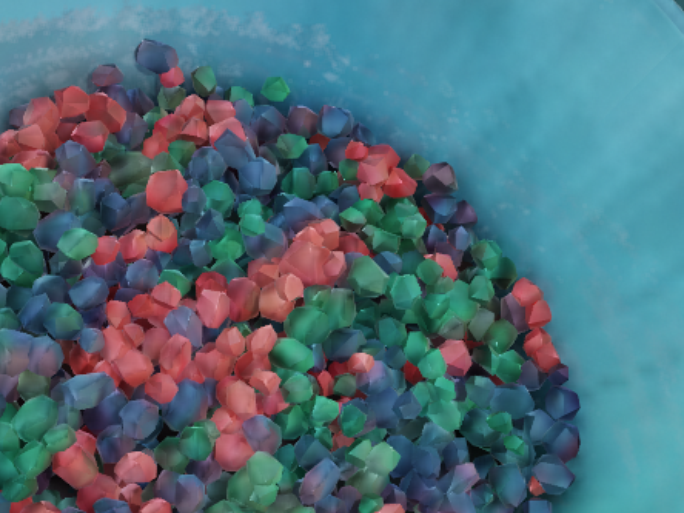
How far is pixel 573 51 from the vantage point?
0.595 feet

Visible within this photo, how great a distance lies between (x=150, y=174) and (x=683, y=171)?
0.299 ft

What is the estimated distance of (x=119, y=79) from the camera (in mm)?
205

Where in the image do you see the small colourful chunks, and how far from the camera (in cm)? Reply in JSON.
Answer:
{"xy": [256, 396], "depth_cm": 19.0}

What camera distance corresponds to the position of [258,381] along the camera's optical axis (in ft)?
0.61

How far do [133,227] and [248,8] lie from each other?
44 mm

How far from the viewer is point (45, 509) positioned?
176mm

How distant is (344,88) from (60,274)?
0.06 m

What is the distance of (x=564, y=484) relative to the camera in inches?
7.12

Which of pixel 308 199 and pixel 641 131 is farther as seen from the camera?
pixel 308 199

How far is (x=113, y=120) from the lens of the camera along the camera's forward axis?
0.20 metres

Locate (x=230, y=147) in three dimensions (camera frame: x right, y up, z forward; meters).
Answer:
(-0.020, 0.019, 0.202)

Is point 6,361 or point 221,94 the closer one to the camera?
point 6,361

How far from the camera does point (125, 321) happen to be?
187 mm

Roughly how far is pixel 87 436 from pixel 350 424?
0.138 feet

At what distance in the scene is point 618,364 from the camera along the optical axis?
0.18 m

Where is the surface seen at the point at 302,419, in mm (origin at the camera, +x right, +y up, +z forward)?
(-7, -27, 188)
